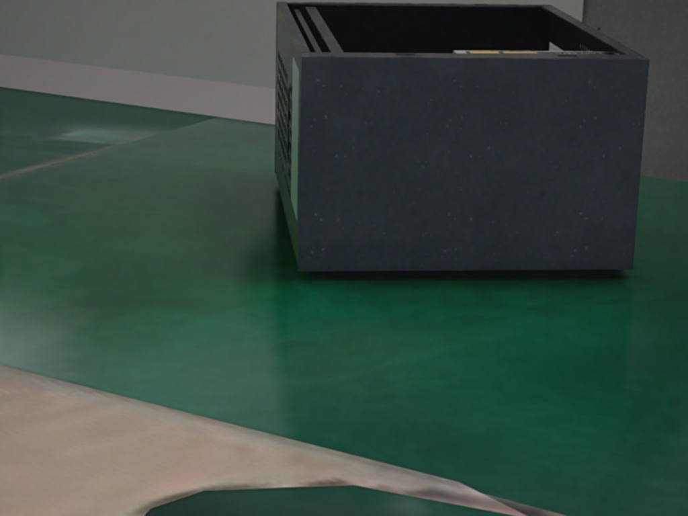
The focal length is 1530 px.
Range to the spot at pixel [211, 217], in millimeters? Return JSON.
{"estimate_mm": 1389}
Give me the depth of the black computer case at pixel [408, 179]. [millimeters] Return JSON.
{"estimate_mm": 1194}
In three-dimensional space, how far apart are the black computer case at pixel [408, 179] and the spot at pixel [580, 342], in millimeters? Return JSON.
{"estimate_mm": 202}
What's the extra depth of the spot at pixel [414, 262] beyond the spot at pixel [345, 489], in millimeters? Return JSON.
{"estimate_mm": 373}
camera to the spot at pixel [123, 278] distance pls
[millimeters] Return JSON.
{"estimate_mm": 1204}
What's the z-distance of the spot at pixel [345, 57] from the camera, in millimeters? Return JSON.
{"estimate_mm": 1162}
